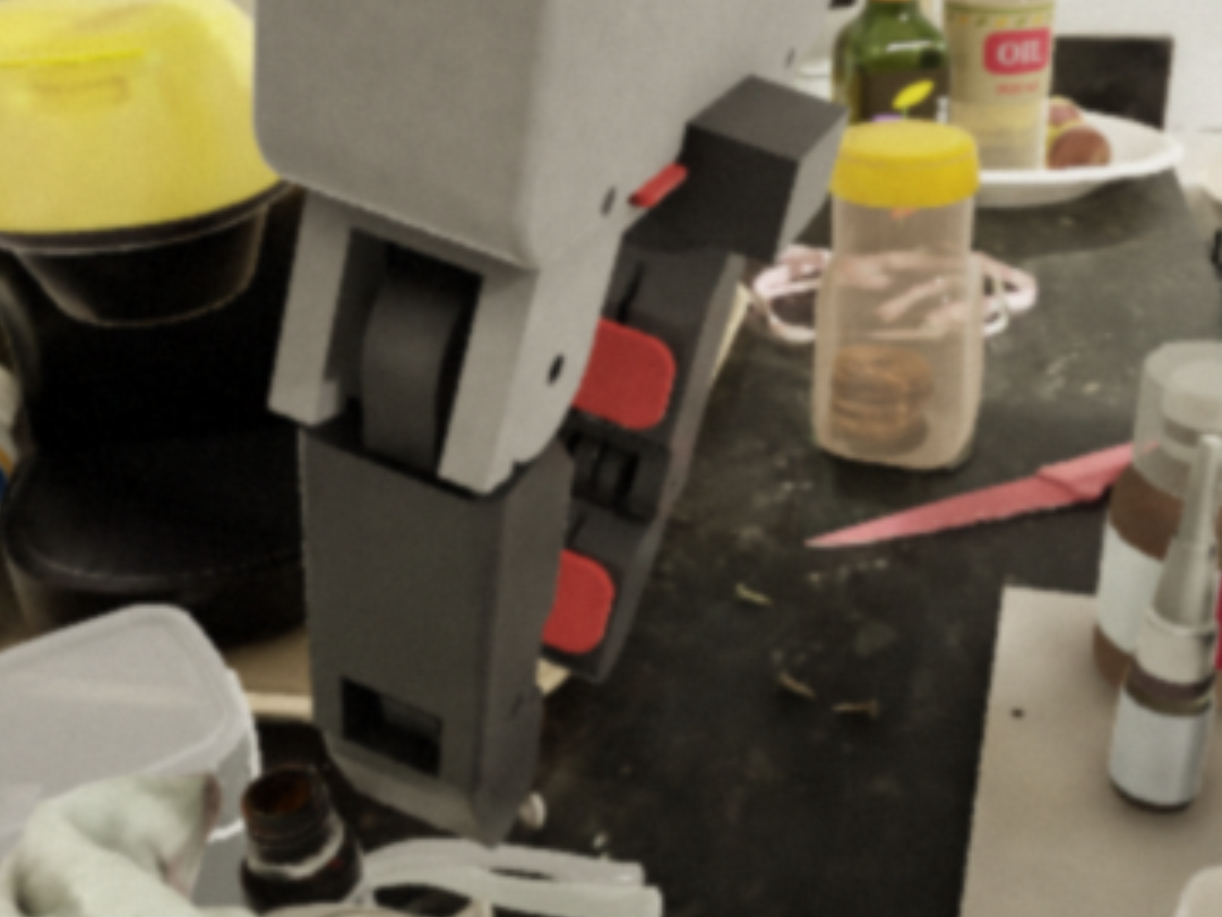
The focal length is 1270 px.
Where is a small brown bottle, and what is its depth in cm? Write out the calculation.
Location: (276, 803)
Edges: (300, 764), (309, 906)
Apparent span = √((309 - 300)² + (906 - 764)²) = 142 px
Actual span ≈ 3.6 cm
Distance from the camera = focal length × actual span / apparent span = 1270 × 3.6 / 142 = 32.2 cm
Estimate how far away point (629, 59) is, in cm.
19.6
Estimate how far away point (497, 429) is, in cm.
20.6
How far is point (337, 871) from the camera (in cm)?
33.5
